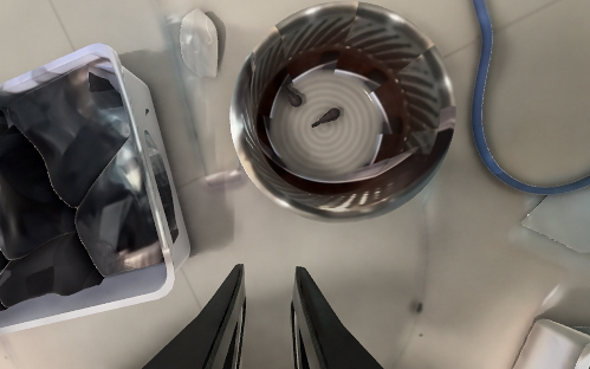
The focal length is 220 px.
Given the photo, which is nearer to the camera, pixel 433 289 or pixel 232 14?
pixel 232 14

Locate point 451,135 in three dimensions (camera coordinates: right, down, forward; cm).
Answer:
(11.3, -3.9, 19.1)

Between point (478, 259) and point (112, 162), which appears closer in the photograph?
point (112, 162)

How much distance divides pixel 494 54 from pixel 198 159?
32.0 cm

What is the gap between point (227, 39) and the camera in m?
0.224

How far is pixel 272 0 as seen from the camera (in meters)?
0.225

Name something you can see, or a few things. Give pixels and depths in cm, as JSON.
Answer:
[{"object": "translucent sheet", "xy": [579, 218], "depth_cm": 27.2}, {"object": "black glossy scrap", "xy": [80, 127], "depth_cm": 16.8}, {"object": "steel bowl", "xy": [368, 41], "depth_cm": 20.1}, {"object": "blue cable", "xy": [493, 164], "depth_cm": 25.3}]

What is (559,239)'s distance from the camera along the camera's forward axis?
272 mm

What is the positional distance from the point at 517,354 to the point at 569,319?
0.061 m

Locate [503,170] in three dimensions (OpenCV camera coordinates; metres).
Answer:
(0.195, -0.016, 0.255)

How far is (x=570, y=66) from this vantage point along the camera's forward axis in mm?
260

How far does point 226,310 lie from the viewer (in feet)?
0.209

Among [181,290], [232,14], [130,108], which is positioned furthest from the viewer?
[181,290]

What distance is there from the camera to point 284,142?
0.237 m

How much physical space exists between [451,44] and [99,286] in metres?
0.439

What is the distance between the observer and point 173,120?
0.226 metres

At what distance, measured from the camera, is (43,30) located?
0.663 feet

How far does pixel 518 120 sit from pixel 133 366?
1.615 ft
